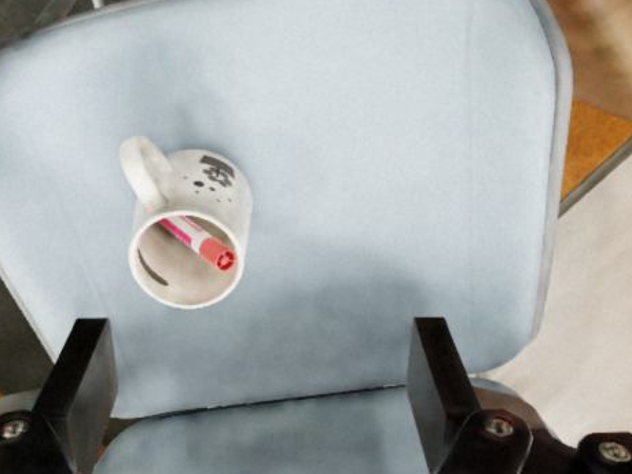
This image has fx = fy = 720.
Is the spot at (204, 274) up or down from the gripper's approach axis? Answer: Down.
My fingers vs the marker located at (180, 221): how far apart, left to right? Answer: 7.1 centimeters left.
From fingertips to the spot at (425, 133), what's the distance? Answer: 44.1 centimeters.
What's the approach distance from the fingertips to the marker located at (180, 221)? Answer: 37.6 centimeters.
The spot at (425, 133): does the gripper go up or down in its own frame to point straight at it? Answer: Down.
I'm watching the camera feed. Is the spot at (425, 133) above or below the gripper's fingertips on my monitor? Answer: Above.
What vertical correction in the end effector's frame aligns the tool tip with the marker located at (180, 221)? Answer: 13.0 centimeters down.
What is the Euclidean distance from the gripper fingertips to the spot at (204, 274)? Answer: 42.6 centimeters.
